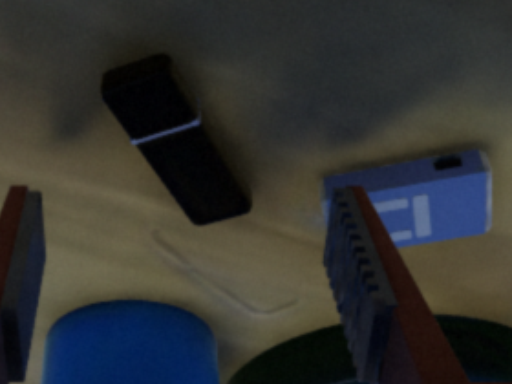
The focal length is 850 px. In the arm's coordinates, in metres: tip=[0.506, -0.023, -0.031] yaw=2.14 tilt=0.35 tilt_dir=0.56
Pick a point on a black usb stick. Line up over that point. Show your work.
Black usb stick: at (160, 86)
Spot straight below the gripper: (182, 140)
Error right in the picture ≈ -0.005 m
Error up in the picture ≈ 0.018 m
Picture right, in the arm's axes = (cos(yaw), sin(yaw)) = (cos(2.14), sin(2.14)) = (-0.539, 0.842)
Picture up, in the arm's axes = (-sin(yaw), cos(yaw)) = (-0.842, -0.539)
Move = error right × picture right + error up × picture up = -0.005 × (-0.539, 0.842) + 0.018 × (-0.842, -0.539) = (-0.012, -0.014) m
Goal = tip + move = (0.506, -0.023) + (-0.012, -0.014) = (0.494, -0.037) m
Length of the move = √((-0.012)² + (-0.014)²) = 0.018 m
Lined up to begin with (within 0.02 m)? 0.018 < 0.02, so yes
